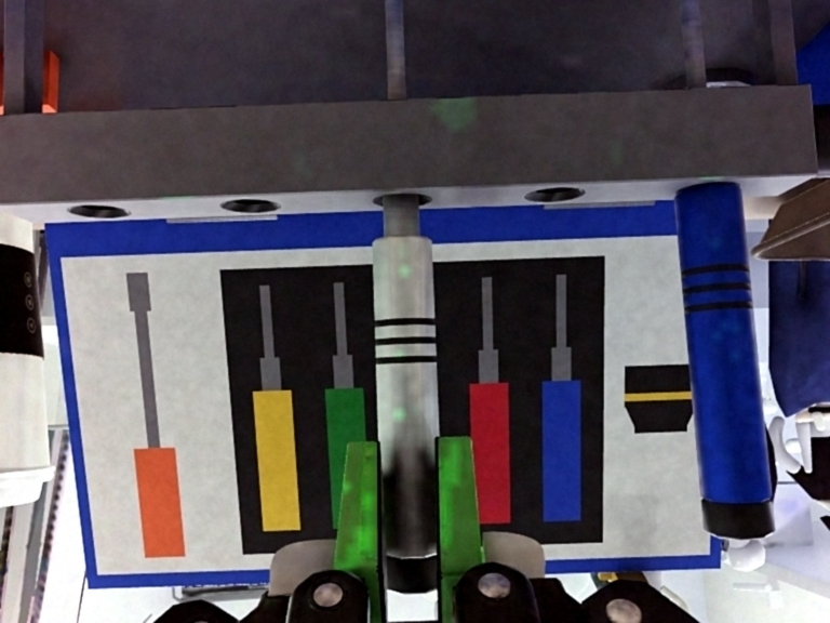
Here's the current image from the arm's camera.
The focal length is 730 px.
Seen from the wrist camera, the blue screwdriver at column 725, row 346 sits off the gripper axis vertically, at 27 mm up.
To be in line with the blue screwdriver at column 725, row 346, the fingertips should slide 66 mm to the right.
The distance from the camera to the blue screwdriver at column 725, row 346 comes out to 152 mm.
